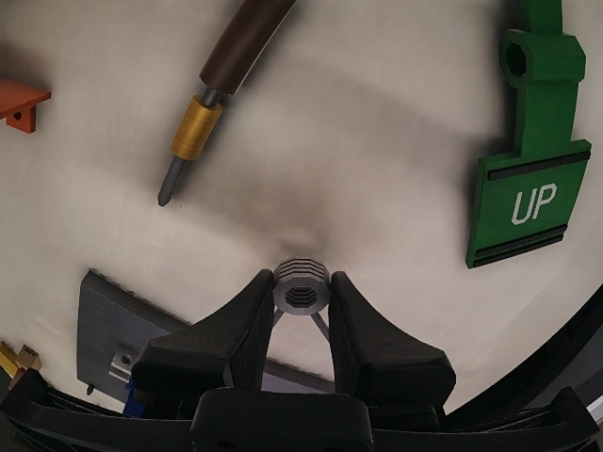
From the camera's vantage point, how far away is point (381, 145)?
0.11 metres

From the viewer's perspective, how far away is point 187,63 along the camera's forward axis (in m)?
0.09

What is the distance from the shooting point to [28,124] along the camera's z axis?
3.82 inches

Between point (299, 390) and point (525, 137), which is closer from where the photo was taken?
point (525, 137)

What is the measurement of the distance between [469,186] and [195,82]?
123mm

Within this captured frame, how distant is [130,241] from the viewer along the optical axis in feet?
0.46

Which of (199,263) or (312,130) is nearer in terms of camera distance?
(312,130)

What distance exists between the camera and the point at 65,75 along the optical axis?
0.09 metres

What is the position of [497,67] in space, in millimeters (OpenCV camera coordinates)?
(77, -63, 89)

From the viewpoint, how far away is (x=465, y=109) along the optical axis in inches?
3.97

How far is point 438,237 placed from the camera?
0.444ft

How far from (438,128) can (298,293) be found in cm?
8.9

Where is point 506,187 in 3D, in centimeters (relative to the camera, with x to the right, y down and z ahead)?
(8.6, -1.6, 10.5)

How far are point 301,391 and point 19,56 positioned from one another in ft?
0.90

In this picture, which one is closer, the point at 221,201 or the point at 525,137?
the point at 525,137

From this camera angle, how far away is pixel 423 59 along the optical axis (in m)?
0.09

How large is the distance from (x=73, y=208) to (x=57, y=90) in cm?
6.4
